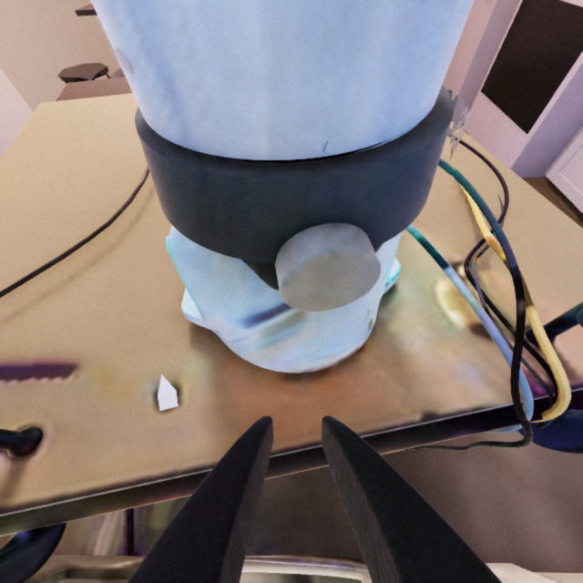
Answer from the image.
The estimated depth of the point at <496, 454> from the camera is 0.878 metres.
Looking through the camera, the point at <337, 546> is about 0.763 metres away.
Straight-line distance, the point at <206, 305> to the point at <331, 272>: 0.107 metres.
